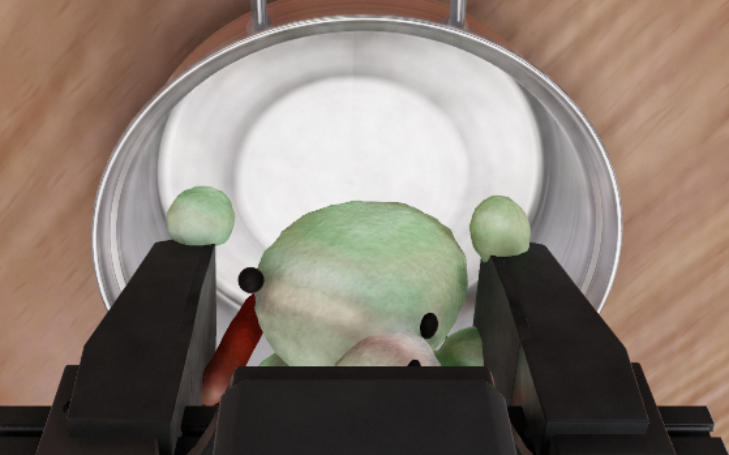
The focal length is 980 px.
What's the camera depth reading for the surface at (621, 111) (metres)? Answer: ~0.207 metres.
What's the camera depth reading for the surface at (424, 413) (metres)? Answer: ~0.093 metres.
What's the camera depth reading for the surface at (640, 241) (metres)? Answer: ~0.226 metres.
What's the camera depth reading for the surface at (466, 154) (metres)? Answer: ~0.207 metres.
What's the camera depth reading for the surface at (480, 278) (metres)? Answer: ~0.168 metres.
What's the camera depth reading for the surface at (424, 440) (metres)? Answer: ~0.090 metres.
